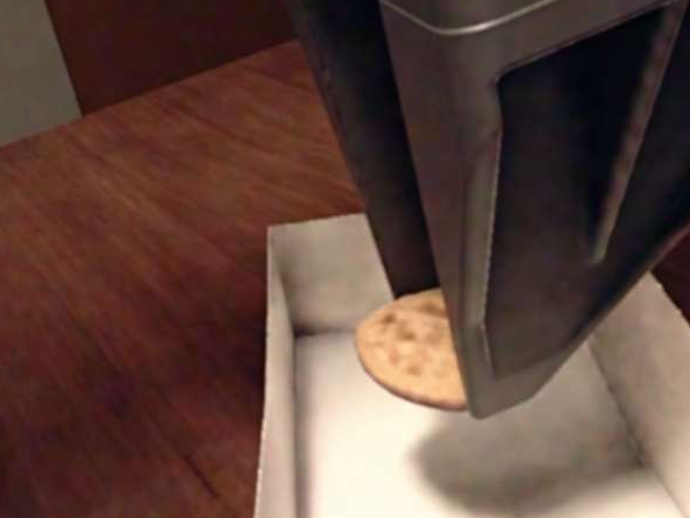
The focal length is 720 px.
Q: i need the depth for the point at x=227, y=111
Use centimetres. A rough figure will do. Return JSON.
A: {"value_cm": 47}
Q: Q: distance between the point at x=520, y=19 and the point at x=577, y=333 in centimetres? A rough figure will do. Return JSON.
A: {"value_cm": 7}
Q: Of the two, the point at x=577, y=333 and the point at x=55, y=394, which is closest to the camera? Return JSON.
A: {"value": "point at x=577, y=333"}
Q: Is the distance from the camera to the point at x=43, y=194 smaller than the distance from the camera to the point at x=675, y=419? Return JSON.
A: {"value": false}
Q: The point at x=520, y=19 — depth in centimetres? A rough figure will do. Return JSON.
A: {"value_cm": 7}
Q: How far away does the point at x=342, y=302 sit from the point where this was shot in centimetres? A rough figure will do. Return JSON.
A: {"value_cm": 26}
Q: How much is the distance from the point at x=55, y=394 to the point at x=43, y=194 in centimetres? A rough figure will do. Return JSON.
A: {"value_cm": 18}
